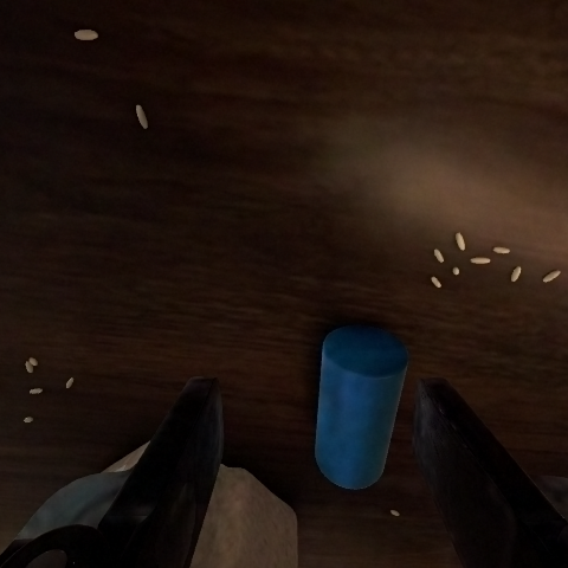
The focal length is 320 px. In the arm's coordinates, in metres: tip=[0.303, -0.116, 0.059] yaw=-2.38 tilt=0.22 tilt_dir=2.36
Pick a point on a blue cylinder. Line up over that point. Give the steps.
Blue cylinder: at (367, 387)
Spot straight below the gripper: (310, 309)
Gap right in the picture ≈ 0.018 m
Gap up in the picture ≈ -0.012 m
Picture right, in the arm's axes = (cos(yaw), sin(yaw)) = (cos(-2.38), sin(-2.38)) = (-0.724, -0.690)
Picture up, in the arm's axes = (-sin(yaw), cos(yaw)) = (0.690, -0.724)
Move = gap right · picture right + gap up · picture up = 0.018 · (-0.724, -0.690) + (-0.012) · (0.690, -0.724) = (-0.021, -0.004) m
Target = tip + move = (0.303, -0.116) + (-0.021, -0.004) = (0.282, -0.120) m
Distance to move = √((-0.021)² + (-0.004)²) = 0.021 m
Lined up to begin with (within 0.02 m)? 0.021 ≥ 0.02, so no
